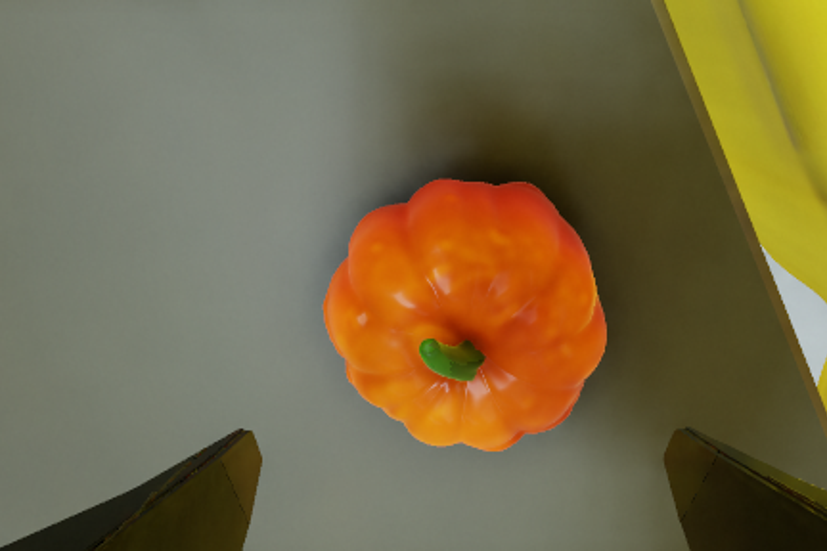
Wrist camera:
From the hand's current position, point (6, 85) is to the left.
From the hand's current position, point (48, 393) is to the left.
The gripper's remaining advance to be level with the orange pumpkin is 0.039 m.
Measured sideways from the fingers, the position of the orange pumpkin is 0.005 m right.
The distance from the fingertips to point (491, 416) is 0.047 m.
